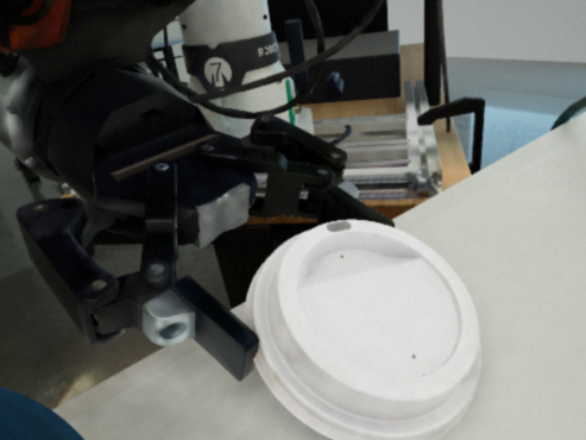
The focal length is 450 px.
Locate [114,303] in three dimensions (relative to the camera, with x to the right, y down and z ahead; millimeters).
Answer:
(-60, 28, 154)

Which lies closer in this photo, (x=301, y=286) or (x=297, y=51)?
(x=301, y=286)

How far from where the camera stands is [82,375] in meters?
1.43

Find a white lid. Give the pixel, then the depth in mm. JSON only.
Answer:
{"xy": [375, 381], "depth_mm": 137}

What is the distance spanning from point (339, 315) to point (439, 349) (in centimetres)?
3.6

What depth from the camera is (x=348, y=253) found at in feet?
0.60

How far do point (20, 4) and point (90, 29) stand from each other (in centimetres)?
4.0

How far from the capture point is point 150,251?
0.545 ft

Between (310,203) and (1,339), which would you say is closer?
(310,203)

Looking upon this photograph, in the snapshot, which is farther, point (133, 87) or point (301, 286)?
point (133, 87)

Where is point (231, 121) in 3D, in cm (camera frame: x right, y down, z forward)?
(-7.6, -12.1, 55.8)

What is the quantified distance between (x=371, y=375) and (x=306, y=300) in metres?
0.03

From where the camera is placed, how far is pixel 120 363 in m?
1.45

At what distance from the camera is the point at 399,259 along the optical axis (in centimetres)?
18.3

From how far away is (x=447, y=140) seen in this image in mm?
687

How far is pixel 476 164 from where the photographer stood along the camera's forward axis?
0.66 meters

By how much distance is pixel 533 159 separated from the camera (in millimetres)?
339

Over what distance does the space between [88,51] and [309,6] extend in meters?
0.15
